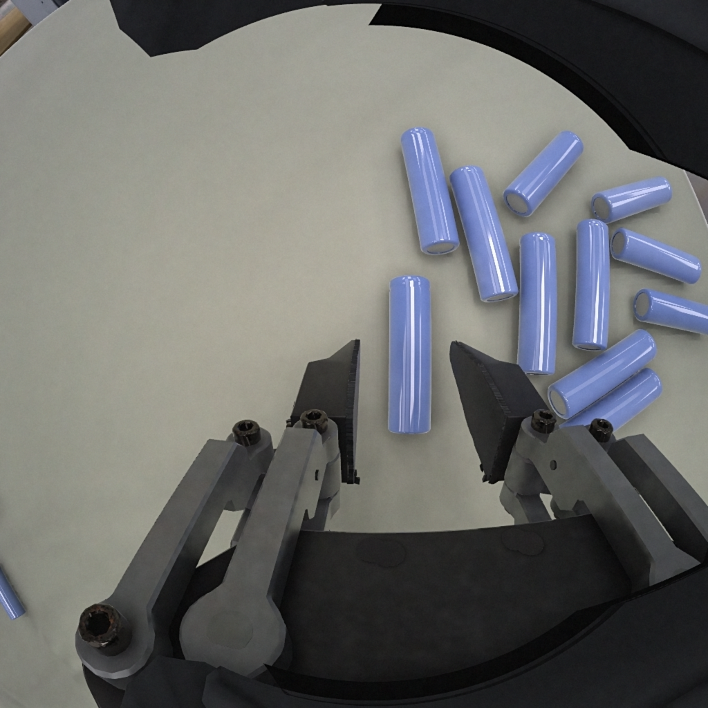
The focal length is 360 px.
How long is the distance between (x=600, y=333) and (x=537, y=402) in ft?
0.313

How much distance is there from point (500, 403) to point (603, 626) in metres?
0.073

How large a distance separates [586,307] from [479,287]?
0.054 meters

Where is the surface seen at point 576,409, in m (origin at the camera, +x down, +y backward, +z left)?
(0.025, -0.140, -0.099)

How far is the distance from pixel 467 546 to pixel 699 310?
208mm

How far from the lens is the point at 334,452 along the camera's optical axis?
7.0 centimetres

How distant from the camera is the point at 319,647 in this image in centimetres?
3.1

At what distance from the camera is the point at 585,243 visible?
14.9 centimetres

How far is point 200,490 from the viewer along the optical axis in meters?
0.045

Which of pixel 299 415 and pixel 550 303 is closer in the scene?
pixel 299 415

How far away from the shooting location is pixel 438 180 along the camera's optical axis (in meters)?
0.151

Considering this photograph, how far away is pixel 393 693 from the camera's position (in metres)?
0.011

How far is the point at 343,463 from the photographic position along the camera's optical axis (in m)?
0.082

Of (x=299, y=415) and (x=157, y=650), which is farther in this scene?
(x=299, y=415)

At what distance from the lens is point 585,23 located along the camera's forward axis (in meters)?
0.010

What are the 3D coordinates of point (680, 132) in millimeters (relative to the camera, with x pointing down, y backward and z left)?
(-10, -9, -15)

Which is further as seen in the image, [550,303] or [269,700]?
[550,303]
